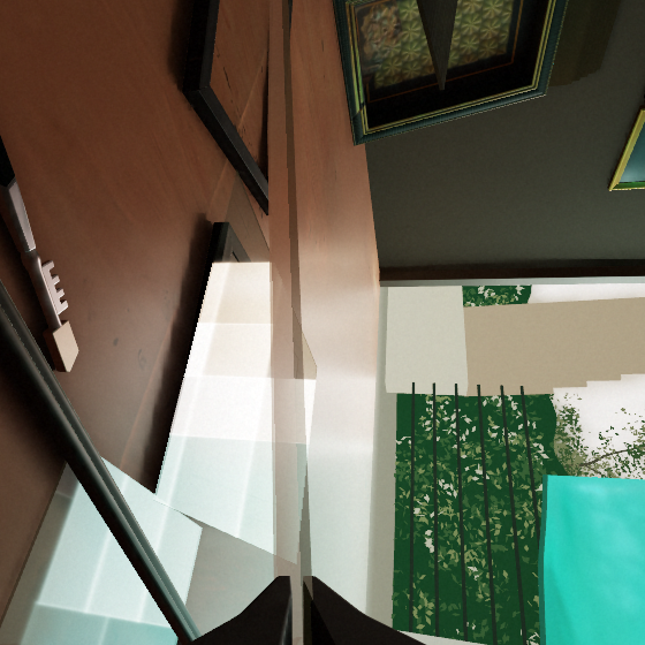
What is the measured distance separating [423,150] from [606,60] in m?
0.606

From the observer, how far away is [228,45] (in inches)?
20.64

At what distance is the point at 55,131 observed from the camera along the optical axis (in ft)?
0.880

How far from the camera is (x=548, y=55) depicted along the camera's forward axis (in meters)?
1.403

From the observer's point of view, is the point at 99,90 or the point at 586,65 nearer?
the point at 99,90

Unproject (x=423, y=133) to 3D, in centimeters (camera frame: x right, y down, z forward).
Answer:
(36.2, -69.3, 183.1)

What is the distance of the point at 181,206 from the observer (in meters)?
0.421

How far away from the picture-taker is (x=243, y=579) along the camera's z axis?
58.6 cm

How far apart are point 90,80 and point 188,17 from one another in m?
0.181

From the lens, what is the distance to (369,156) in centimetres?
194.0

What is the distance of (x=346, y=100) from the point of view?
140.7cm

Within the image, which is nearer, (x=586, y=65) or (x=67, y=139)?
(x=67, y=139)

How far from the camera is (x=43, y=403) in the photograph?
9.82 inches

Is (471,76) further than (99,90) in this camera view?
Yes

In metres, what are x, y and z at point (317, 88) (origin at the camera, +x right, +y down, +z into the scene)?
(-0.013, -0.478, 1.001)

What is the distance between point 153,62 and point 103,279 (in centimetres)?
18.3

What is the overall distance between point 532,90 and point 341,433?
3.726 feet
